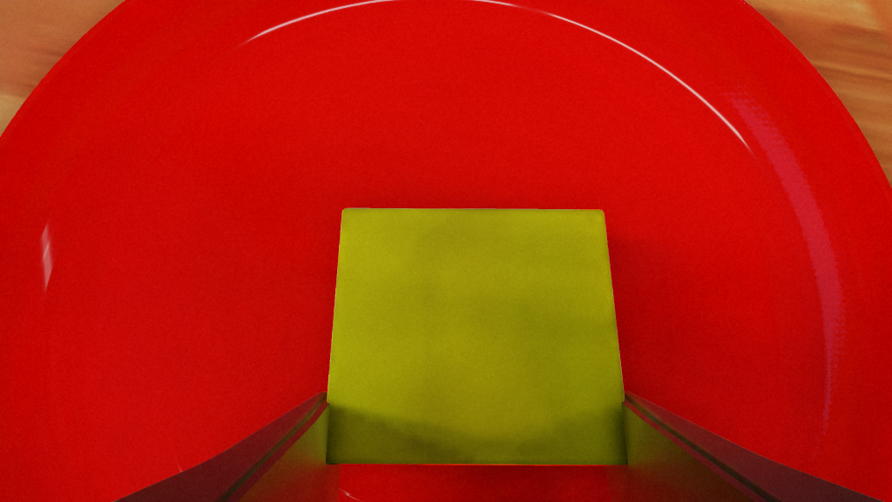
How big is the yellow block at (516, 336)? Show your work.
Actual size ~ 4.0 cm
Opposite edges: (332, 336), (618, 337)
Size in the image = sqrt((618 - 332)**2 + (337 - 336)**2) = 286 px
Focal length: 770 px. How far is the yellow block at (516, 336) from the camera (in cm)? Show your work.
Distance = focal length * actual size / size in the image = 770 * 4.0 / 286 = 10.8 cm
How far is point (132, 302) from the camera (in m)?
0.161
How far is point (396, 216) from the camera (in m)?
0.117
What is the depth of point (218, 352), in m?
0.156
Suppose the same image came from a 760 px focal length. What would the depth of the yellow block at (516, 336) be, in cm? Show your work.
Distance = focal length * actual size / size in the image = 760 * 4.0 / 286 = 10.6 cm
